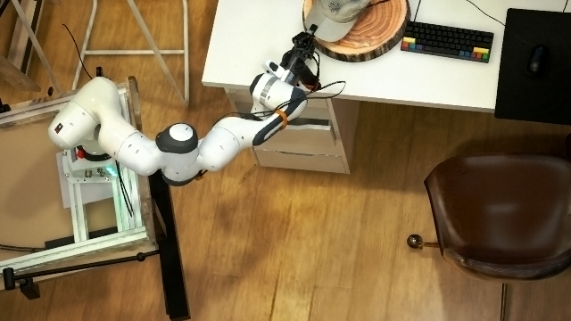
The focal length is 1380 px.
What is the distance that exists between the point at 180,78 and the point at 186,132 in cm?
145.1

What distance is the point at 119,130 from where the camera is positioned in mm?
4043

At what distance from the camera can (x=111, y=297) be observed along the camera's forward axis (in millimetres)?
5095

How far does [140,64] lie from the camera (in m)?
5.473

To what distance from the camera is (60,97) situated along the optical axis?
461.0 centimetres

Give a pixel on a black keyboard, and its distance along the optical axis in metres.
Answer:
[465,49], 4.436 metres

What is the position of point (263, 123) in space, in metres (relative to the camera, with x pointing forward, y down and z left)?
(4.158, -0.112, 0.066)

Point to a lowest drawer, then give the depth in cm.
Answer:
(285, 158), 509.2 cm

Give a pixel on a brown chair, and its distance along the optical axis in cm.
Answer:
(474, 204), 453.5 cm

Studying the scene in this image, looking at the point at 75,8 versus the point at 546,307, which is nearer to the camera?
the point at 546,307

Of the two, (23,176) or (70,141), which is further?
(23,176)

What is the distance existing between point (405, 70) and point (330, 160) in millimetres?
692

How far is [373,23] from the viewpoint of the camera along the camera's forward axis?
447.2cm

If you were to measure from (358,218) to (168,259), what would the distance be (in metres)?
0.718

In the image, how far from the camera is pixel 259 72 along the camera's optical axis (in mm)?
4534

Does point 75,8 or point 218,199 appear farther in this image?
point 75,8

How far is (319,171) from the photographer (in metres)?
5.183

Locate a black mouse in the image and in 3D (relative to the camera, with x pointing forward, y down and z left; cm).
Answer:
(539, 66), at (436.3, -29.9, -80.5)

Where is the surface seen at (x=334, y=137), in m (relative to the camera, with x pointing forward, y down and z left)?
(4.801, -0.079, -0.170)

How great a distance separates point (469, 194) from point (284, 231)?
84.2 centimetres

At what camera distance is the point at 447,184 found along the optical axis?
456.0cm
